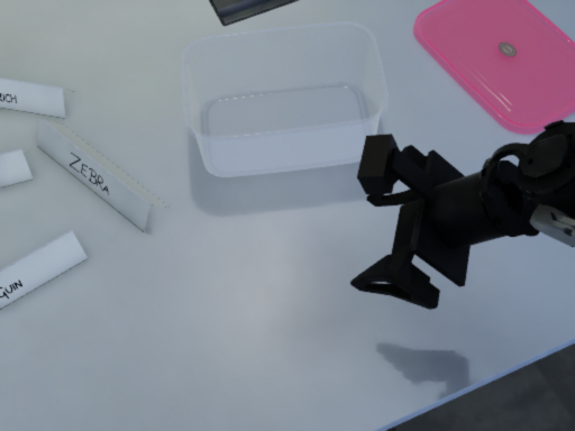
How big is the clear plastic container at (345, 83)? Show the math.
Actual span ≈ 24.2 cm
Edge pixels: (183, 110), (387, 87)
Span in pixels = √((387 − 183)² + (110 − 87)²) = 205 px
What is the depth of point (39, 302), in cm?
94.4
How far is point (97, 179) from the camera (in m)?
1.006
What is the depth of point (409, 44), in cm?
112.6
